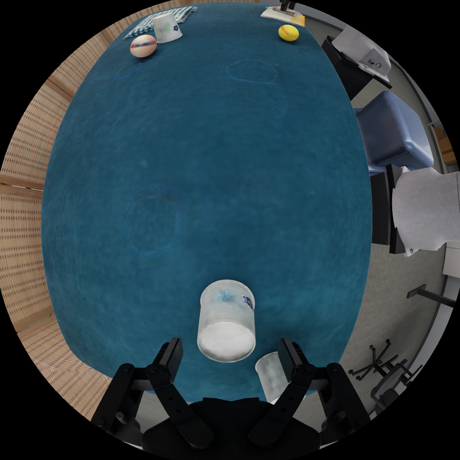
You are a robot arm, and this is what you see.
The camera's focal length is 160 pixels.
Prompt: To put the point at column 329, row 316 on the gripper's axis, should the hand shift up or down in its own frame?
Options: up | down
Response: down

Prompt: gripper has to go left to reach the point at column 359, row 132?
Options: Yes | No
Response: No

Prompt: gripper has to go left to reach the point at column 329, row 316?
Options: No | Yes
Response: No

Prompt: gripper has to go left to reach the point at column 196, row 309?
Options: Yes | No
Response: Yes

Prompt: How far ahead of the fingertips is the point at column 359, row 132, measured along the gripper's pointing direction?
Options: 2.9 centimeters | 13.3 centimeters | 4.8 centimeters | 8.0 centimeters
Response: 8.0 centimeters

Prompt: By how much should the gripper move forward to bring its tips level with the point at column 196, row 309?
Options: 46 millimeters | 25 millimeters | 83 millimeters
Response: 83 millimeters

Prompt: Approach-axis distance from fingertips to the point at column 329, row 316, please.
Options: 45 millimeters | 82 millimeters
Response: 82 millimeters

